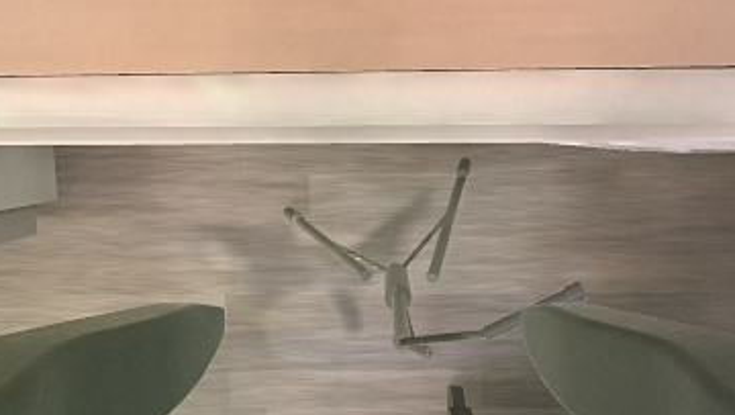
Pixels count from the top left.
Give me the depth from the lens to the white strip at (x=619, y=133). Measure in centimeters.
It's about 16.6 centimeters away.
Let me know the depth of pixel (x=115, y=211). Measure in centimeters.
104.4 centimeters, roughly.
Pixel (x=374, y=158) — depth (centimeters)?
About 101.3 centimeters from the camera.
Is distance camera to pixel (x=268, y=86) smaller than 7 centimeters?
no
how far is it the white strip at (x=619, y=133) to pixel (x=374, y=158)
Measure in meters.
Somewhere around 0.853 meters.
